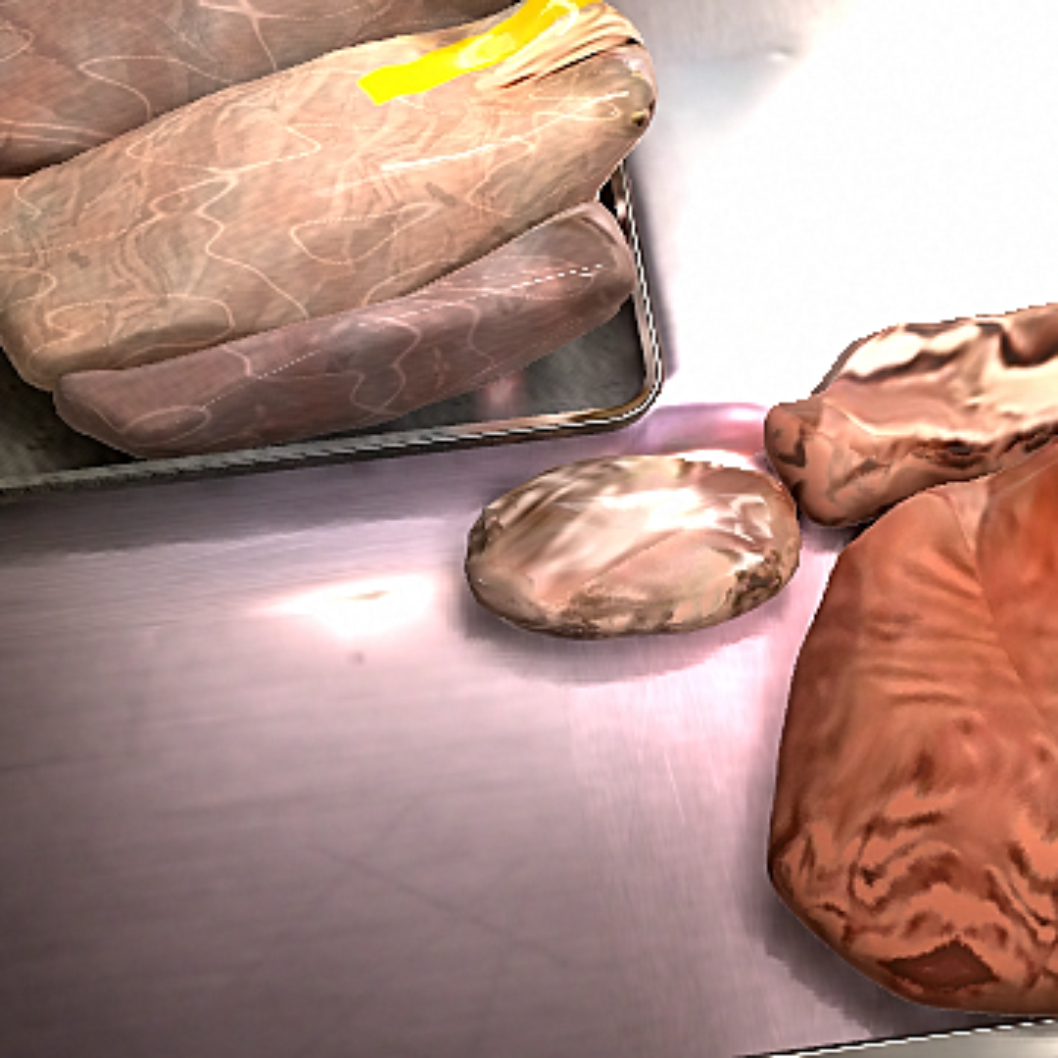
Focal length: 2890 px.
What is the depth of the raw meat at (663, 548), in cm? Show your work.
True span: about 19.1 cm
Edge pixels: (468, 548), (802, 548)
Span in the image = 802 - 468 = 334 px
Distance from the camera = focal length * true span / span in the image = 2890 * 19.1 / 334 = 165.3 cm
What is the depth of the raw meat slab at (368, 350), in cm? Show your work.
True span: about 32.1 cm
Edge pixels: (98, 440), (631, 263)
Span in the image = sqrt((631 - 98)^2 + (440 - 263)^2) = 562 px
Distance from the camera = focal length * true span / span in the image = 2890 * 32.1 / 562 = 165.1 cm
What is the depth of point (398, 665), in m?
1.648
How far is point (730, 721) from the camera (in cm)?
164.0
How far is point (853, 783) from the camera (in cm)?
155.9
